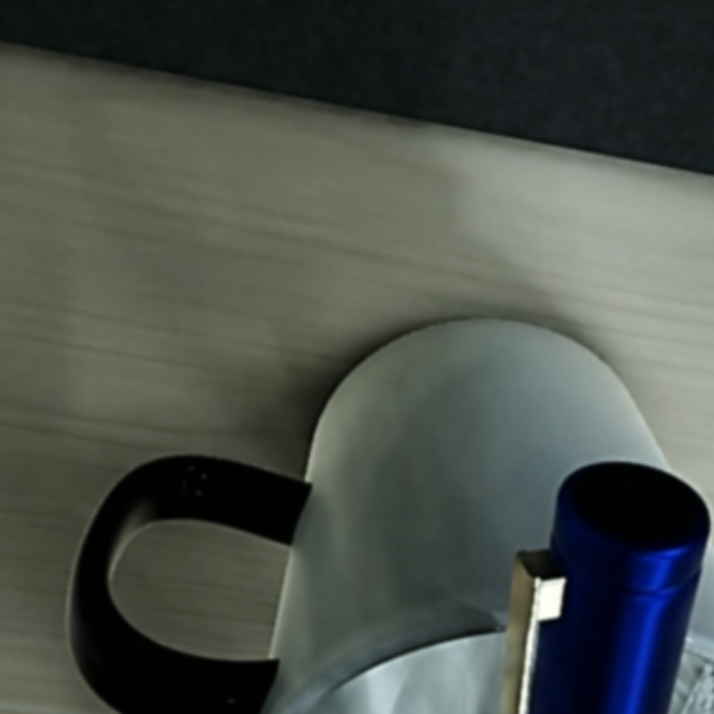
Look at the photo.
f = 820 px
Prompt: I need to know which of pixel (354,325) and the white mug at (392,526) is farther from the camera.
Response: pixel (354,325)

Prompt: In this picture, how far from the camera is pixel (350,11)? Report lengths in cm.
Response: ~14.5 cm

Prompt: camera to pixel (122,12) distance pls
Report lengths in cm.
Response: ~14.7 cm

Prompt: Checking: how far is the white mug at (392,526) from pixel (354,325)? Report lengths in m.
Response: ~0.067 m

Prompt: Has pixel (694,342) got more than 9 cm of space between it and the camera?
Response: yes

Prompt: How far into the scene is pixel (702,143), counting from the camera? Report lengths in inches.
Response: ~6.0 in

